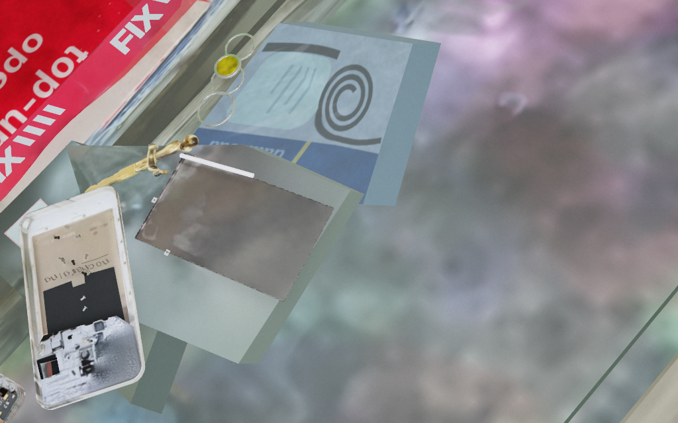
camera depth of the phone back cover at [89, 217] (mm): 799
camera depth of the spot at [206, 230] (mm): 768
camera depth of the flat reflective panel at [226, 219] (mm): 767
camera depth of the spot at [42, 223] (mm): 808
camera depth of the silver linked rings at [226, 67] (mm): 820
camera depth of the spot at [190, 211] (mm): 778
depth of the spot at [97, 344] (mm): 747
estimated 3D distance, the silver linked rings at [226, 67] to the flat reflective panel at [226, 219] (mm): 126
